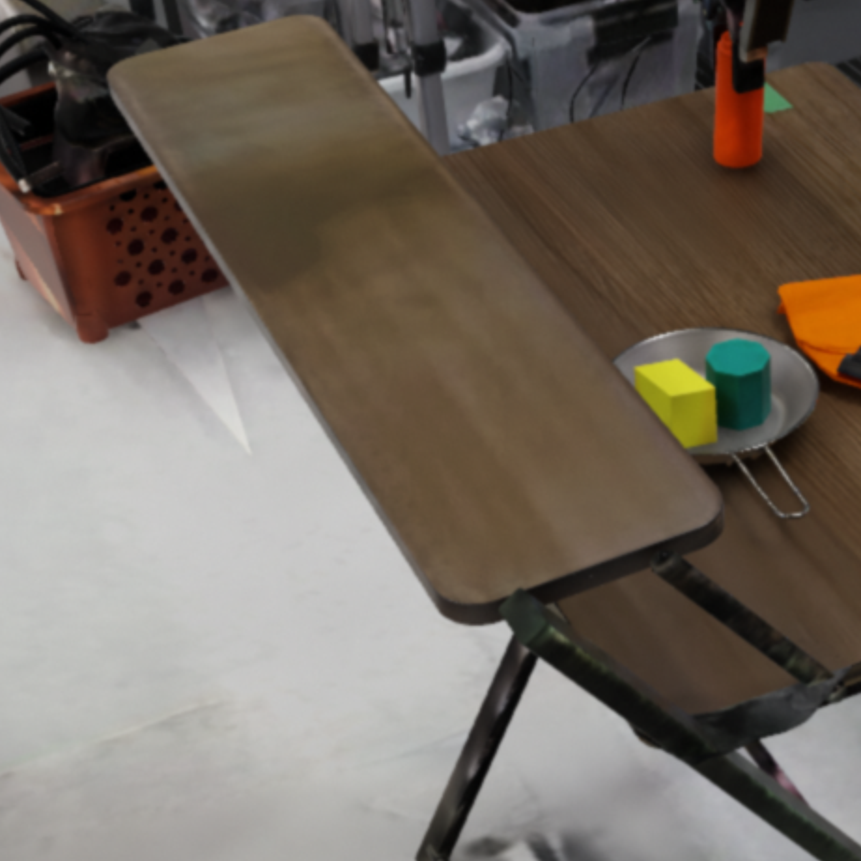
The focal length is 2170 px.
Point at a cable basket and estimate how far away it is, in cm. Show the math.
Location: (83, 178)
Edge pixels: (60, 17), (106, 337)
Apparent size = √((106 - 60)² + (337 - 17)²) = 323 px
Actual size ≈ 37.9 cm
Distance = focal length × actual size / apparent size = 2170 × 37.9 / 323 = 254.6 cm
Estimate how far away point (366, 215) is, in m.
1.278
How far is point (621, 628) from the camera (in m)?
1.197
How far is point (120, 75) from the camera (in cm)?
141.8
